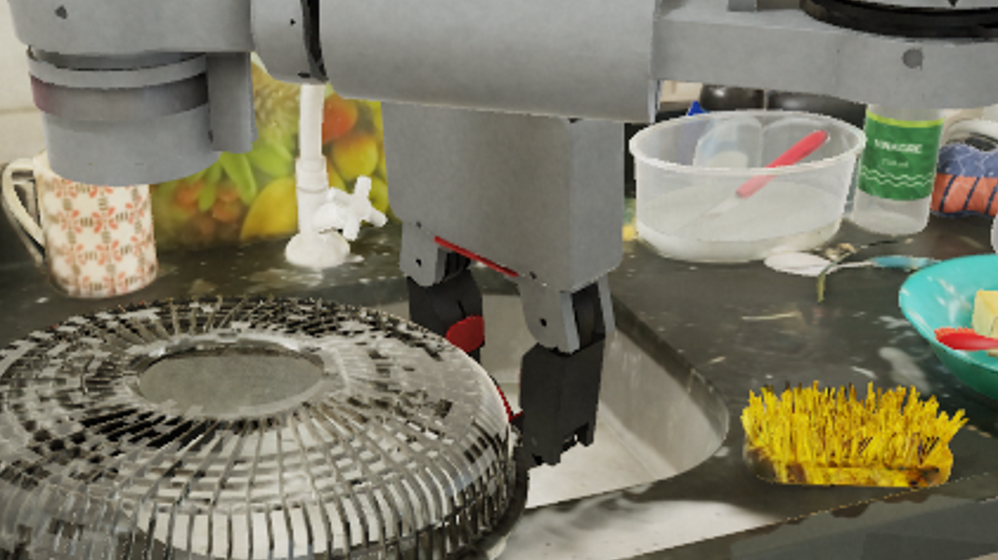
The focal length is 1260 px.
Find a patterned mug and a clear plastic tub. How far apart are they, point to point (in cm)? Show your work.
Patterned mug: pixel (109, 258), depth ≈ 97.5 cm
Clear plastic tub: pixel (746, 211), depth ≈ 102.6 cm
Difference across the image ≈ 50.3 cm
Depth difference = 102.6 - 97.5 = 5.1 cm
Total distance = √(difference across the image² + depth difference²) = √(50.3² + 5.1²) = 50.6 cm
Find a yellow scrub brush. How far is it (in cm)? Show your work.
Position in the image: (843, 440)
Opposite edges: (744, 430), (950, 438)
Size in pixels = √((950 - 744)² + (438 - 430)²) = 206 px
Real size ≈ 12.2 cm
Depth = focal length · real size / size in pixels = 1260 · 12.2 / 206 = 74.6 cm
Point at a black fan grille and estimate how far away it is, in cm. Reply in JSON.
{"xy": [3, 405], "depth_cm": 69.3}
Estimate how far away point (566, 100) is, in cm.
46.0
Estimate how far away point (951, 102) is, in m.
0.42
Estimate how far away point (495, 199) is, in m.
0.77
